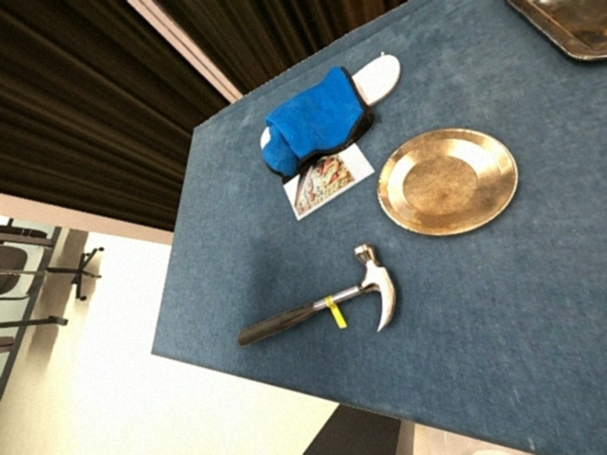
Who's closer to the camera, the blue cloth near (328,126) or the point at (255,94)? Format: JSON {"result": "blue cloth near (328,126)"}
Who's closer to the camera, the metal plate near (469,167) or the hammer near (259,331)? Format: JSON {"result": "metal plate"}
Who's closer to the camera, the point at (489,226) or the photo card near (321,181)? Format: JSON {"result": "point at (489,226)"}
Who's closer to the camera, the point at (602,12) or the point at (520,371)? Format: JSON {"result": "point at (520,371)"}
